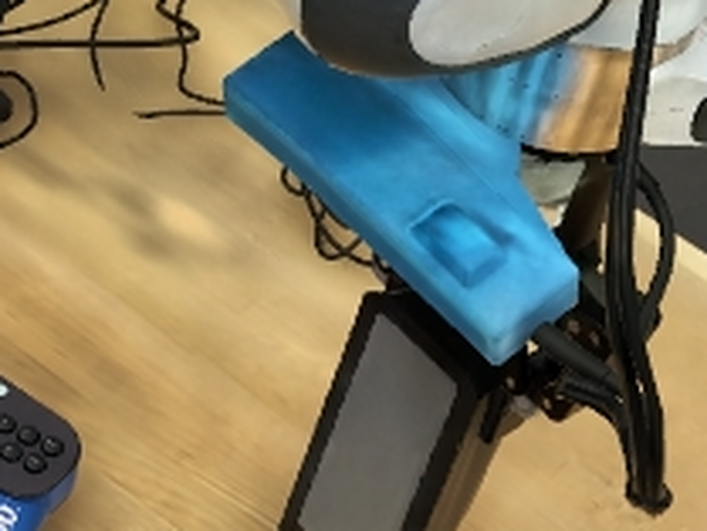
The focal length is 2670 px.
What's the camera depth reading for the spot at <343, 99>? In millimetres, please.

approx. 879 mm

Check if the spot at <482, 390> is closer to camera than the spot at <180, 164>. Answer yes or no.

yes

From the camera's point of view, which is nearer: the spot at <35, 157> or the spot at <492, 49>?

the spot at <492, 49>

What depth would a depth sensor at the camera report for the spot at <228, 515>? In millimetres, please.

approx. 1139 mm

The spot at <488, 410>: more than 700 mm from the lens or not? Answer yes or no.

yes

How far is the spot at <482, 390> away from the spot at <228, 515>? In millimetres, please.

approx. 188 mm

